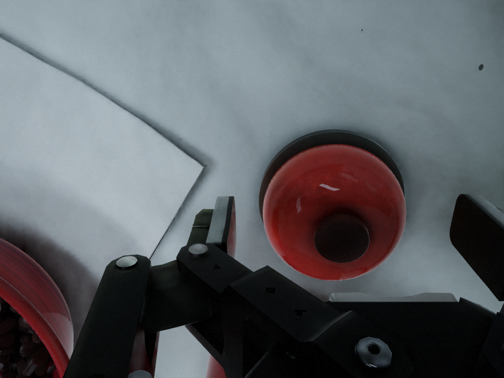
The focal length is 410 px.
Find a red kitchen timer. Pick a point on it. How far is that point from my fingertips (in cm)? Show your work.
Where the fingertips would meet: pixel (337, 204), depth ≈ 17.1 cm
Red kitchen timer: pixel (342, 190), depth ≈ 16.5 cm
Forward = object depth - fingertip depth = 16.5 - 17.1 = -0.6 cm
Right of the fingertips ≈ 0.1 cm
Down from the fingertips ≈ -0.6 cm
Straight-line distance = √(forward² + right² + down²) = √((-0.6)² + 0.1² + (-0.6)²) = 0.9 cm
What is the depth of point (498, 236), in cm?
12.8
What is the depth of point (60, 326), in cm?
19.9
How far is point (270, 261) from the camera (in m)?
0.224
